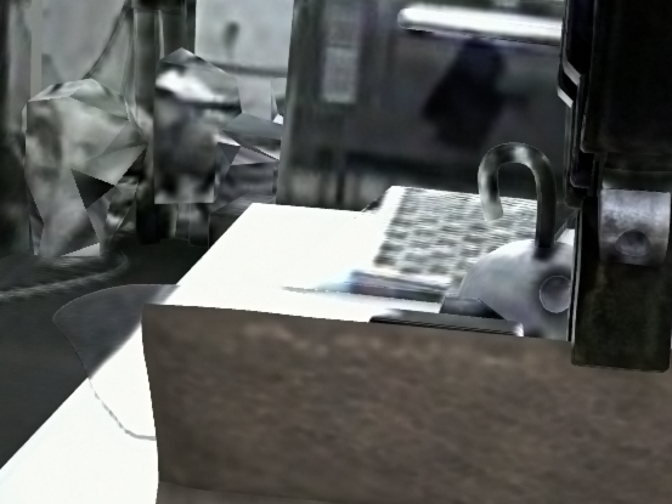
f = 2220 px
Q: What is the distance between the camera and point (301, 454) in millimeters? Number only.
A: 534
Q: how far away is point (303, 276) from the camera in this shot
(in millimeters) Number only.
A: 1600
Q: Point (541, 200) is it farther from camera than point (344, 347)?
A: yes
